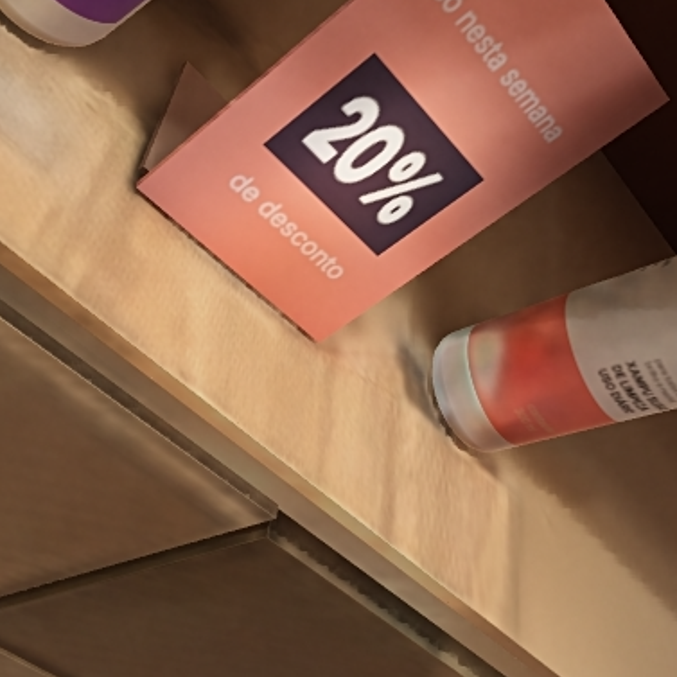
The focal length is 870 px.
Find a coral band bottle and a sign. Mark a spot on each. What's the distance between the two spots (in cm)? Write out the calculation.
Coral band bottle: pixel (510, 378), depth ~ 37.0 cm
Sign: pixel (444, 67), depth ~ 27.8 cm
Offset across the image ~ 12.2 cm
Depth offset = 37.0 - 27.8 = 9.2 cm
Total distance = sqrt(offset across the image**2 + depth offset**2) = sqrt(12.2**2 + 9.2**2) = 15.3 cm
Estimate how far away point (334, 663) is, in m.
0.428
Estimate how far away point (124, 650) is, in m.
0.464
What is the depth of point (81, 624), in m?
0.447
